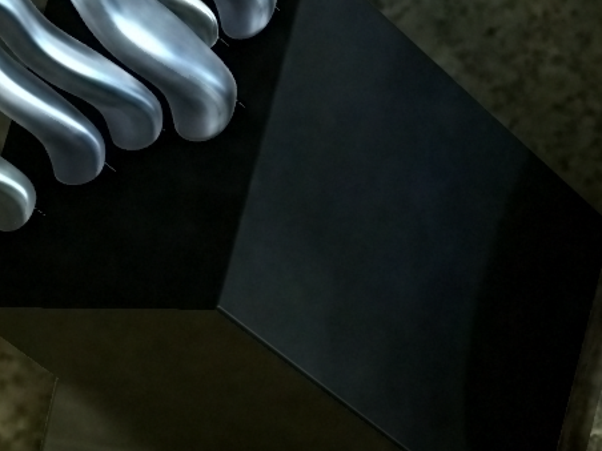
Prompt: what's the real distance the knife near 196,103 to the point at 366,334
Response: around 0.108 metres

Prompt: Find out if the knife near 196,103 is farther than 3 metres from the camera
Reply YES or NO.
Response: NO

Prompt: Could you work out the distance between the point at 171,248 and the point at 235,314?
Response: around 0.032 metres

